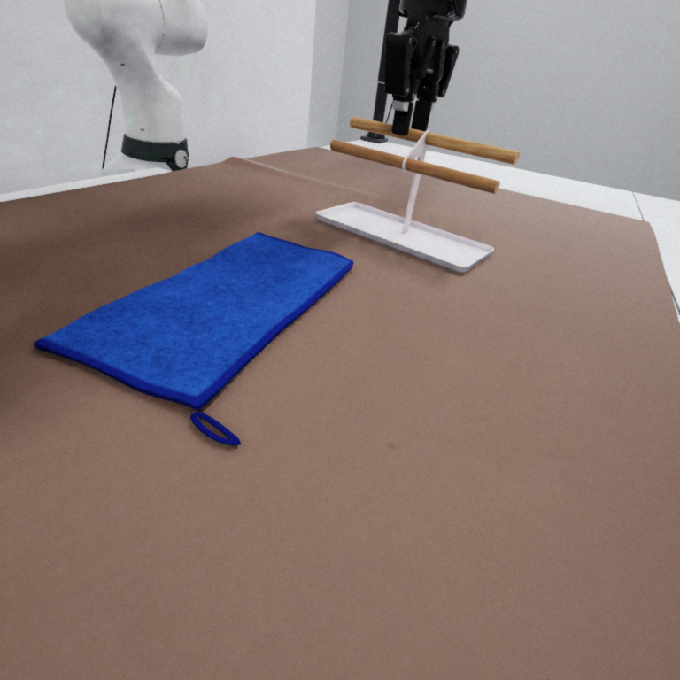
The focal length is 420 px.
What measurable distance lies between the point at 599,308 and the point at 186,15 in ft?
2.73

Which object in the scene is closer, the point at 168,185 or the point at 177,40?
the point at 168,185

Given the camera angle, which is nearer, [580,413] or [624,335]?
[580,413]

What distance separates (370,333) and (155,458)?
20.9 cm

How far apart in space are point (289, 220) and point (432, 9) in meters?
0.30

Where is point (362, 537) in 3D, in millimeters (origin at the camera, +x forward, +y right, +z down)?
(221, 12, 103)

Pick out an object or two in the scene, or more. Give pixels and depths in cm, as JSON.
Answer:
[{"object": "white towel rack", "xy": [383, 227], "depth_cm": 62.6}, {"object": "blue towel", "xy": [173, 346], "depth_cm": 32.7}]

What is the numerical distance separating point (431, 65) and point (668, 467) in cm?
49.2

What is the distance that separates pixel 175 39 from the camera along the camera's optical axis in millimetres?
760

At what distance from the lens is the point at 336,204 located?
711 mm

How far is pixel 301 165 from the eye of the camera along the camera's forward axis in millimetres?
926

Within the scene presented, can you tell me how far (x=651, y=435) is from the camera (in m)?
0.31

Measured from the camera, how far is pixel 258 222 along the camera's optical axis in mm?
596

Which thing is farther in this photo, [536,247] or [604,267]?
[536,247]

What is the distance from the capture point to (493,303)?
0.47m

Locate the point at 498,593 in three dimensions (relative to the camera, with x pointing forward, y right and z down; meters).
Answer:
(0.204, 0.077, 0.123)

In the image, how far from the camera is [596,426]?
1.028 feet

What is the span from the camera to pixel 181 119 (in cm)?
83.1
